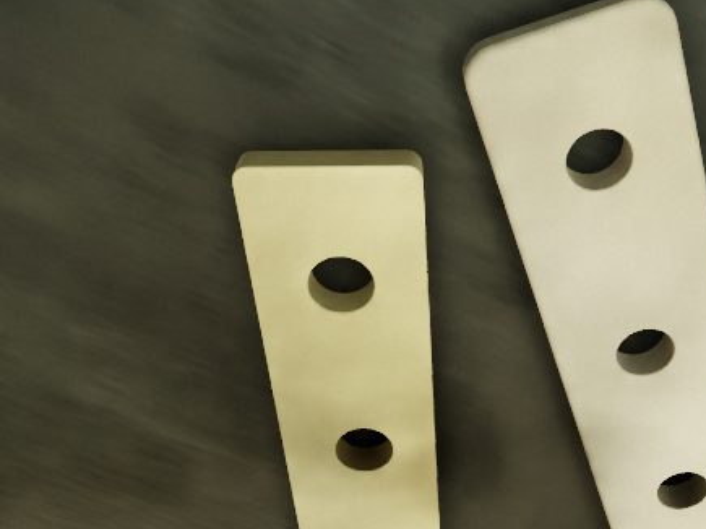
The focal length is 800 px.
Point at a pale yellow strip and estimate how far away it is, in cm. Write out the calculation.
Position in the image: (314, 335)
Endpoints: (279, 421), (434, 414)
Size in the image = sqrt((434 - 279)^2 + (421 - 414)^2) = 155 px
True size: about 2.8 cm
Distance from the camera = focal length * true size / size in the image = 800 * 2.8 / 155 = 14.5 cm
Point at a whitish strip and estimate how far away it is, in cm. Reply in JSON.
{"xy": [536, 75], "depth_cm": 11.1}
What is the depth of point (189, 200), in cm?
12.8
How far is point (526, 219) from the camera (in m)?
0.123
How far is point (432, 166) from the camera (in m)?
0.126
